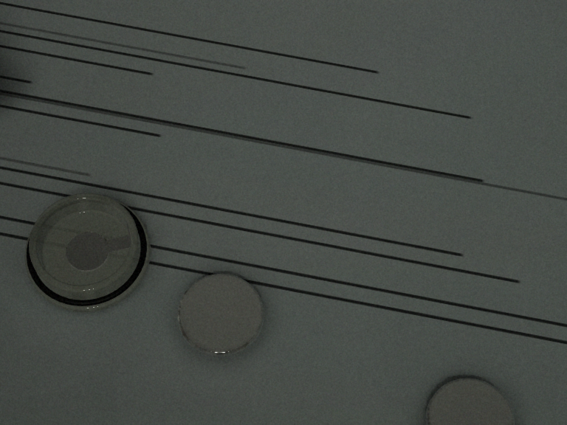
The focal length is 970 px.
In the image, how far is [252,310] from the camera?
22.6 cm

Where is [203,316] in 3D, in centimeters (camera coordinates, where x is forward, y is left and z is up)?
(22.5, 1.9, -2.4)

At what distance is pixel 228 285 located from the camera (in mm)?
228

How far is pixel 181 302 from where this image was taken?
0.741 ft

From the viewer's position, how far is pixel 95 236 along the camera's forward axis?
0.233 m

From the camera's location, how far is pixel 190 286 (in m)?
0.228

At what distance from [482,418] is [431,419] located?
1.2 centimetres

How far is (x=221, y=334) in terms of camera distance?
0.731 ft

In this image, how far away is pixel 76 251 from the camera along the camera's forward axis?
9.11 inches

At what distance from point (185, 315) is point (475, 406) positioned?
6.9 centimetres

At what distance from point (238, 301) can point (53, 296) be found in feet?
0.140

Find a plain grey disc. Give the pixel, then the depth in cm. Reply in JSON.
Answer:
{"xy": [218, 311], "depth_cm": 22.5}

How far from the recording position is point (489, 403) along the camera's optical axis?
0.715ft

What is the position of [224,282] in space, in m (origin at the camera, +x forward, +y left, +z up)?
(0.228, 0.014, -0.017)
